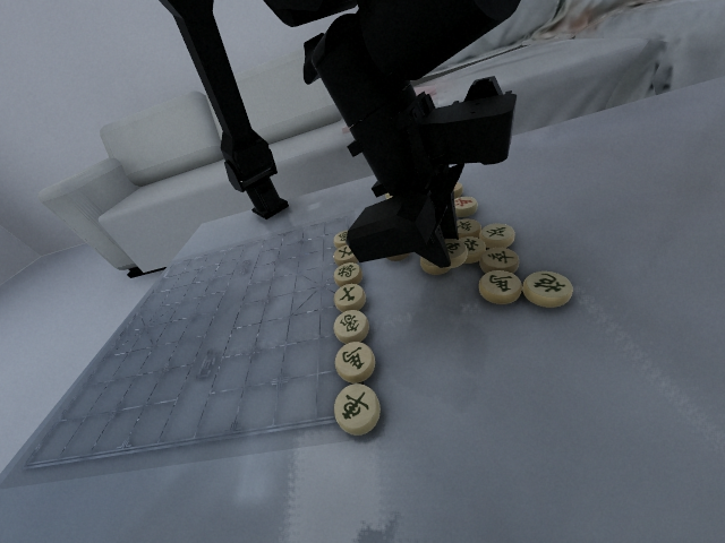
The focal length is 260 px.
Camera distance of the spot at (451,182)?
approx. 0.26 meters
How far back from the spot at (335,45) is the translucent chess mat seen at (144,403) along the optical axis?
approx. 0.09 meters
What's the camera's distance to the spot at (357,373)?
approx. 0.22 meters
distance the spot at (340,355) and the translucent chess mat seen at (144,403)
approx. 0.23 meters
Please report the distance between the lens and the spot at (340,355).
approx. 0.24 meters
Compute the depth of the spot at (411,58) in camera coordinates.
approx. 0.15 meters
